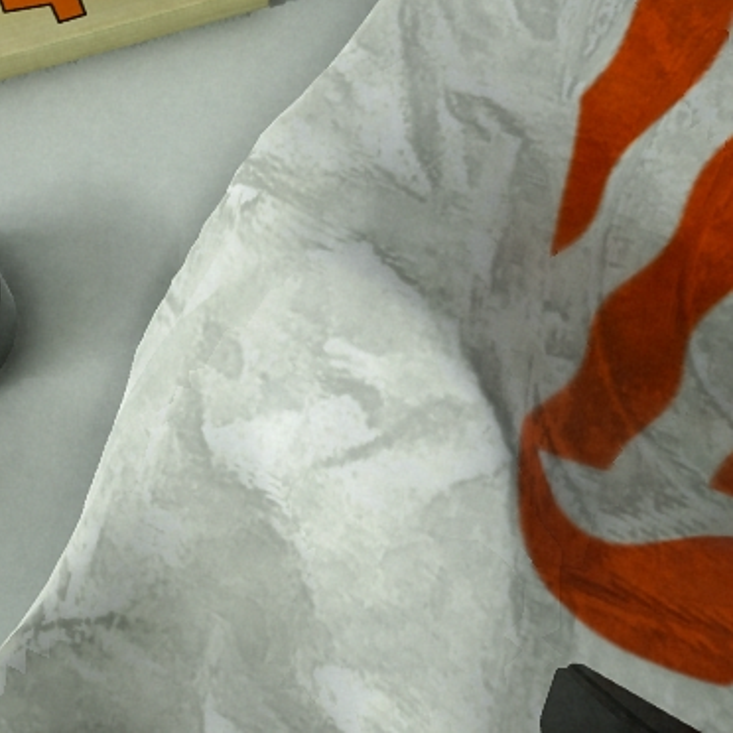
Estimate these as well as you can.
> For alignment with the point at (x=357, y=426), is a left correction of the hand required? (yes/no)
No.
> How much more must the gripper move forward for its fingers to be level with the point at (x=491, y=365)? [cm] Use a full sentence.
The axial distance from the jaws to the point at (x=491, y=365) is 11.3cm.
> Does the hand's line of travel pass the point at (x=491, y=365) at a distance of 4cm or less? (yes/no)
No.
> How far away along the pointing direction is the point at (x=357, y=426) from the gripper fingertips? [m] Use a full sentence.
In the pointing direction, the distance still to close between the jaws and the point at (x=357, y=426) is 0.108m.
